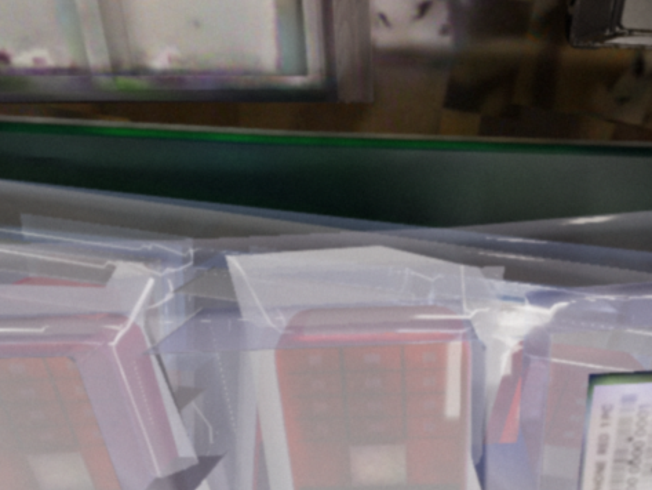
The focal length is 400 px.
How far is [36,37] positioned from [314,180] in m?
0.305

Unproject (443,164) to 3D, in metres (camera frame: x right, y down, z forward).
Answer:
(0.046, -0.031, 0.146)

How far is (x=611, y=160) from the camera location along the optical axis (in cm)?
13.4

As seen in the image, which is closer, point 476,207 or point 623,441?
point 623,441

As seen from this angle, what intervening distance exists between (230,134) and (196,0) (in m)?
0.214

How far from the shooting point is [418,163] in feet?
0.485

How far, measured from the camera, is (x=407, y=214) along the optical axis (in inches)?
6.11

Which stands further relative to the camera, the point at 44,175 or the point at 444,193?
the point at 44,175

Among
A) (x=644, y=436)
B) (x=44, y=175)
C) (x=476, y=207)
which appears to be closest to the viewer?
(x=644, y=436)

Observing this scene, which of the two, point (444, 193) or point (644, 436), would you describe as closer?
point (644, 436)

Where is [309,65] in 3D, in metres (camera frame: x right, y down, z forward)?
(-0.007, -0.127, 0.288)

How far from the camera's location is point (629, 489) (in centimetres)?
10.8

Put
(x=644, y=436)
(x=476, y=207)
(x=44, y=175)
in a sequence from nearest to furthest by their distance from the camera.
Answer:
1. (x=644, y=436)
2. (x=476, y=207)
3. (x=44, y=175)

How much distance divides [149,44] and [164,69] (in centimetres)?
1.9

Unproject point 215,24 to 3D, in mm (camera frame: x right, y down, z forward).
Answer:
(-76, -165, 316)

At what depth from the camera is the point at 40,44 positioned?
343mm

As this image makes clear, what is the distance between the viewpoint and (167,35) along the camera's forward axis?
0.326m

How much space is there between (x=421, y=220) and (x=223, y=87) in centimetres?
21.1

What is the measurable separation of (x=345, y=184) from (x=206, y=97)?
0.224 meters

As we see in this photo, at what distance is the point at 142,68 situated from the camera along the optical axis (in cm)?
33.7

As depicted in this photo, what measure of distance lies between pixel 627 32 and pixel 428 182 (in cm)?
46.8

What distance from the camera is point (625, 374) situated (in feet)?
0.315

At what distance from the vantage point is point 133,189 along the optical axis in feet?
0.563
